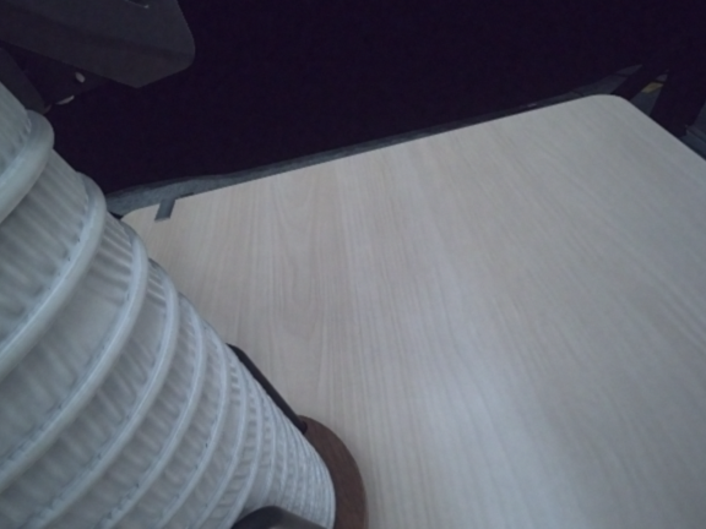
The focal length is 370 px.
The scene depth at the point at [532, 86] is 1.4 m.
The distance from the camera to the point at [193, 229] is 0.4 m.
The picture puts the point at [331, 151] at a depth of 1.6 m.
